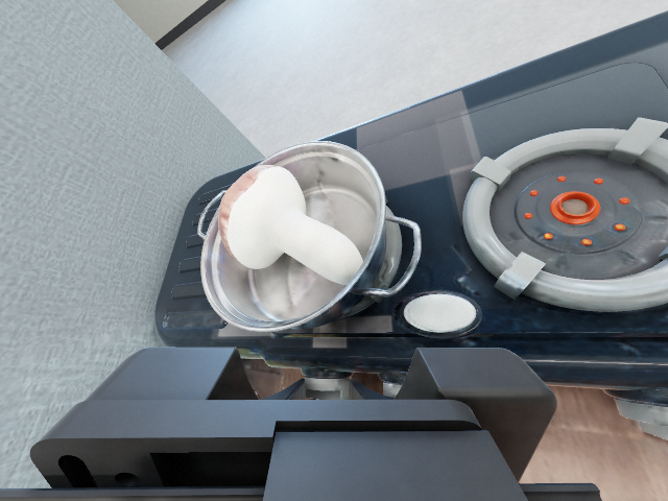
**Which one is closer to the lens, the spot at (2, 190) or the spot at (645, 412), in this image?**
spot at (645, 412)

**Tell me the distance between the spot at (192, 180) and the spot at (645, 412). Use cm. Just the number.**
35.7

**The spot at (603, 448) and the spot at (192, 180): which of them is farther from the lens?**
spot at (192, 180)

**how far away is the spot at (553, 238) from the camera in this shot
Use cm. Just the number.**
10.0

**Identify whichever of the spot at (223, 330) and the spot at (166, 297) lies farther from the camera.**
spot at (166, 297)

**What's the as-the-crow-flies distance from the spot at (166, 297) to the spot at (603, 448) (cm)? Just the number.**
28.3

